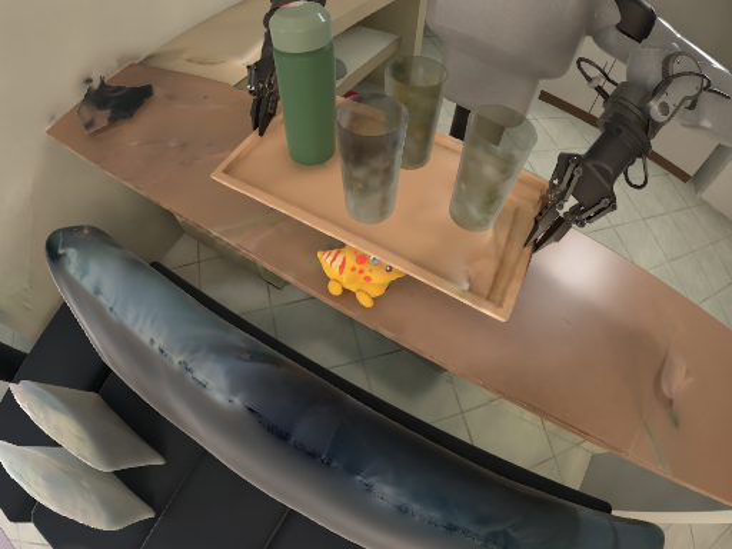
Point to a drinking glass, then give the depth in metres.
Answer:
(495, 142), 0.377 metres

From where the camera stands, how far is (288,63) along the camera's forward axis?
0.346m

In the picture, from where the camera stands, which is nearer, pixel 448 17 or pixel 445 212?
pixel 445 212

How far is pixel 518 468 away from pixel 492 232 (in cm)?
57.6

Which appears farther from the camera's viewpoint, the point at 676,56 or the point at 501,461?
the point at 501,461

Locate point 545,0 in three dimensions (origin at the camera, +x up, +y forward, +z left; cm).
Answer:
(44.1, 44.3, -28.9)

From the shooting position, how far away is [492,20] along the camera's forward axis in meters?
0.530

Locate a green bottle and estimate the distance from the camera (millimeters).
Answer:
(295, 70), 352 millimeters

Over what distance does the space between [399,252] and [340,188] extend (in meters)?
0.118

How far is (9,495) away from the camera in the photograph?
0.741m

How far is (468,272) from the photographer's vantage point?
0.413 meters

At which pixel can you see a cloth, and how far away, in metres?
(92, 109), 0.823 metres

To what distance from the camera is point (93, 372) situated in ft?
3.336

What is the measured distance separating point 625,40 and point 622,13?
0.158 feet

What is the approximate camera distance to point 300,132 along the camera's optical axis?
429 mm

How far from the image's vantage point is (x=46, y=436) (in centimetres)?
87.8

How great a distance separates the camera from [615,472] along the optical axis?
1055 mm

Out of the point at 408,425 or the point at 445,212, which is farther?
the point at 408,425

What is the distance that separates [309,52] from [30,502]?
5.380ft

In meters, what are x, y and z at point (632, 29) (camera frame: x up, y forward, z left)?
(0.399, 0.409, -0.434)
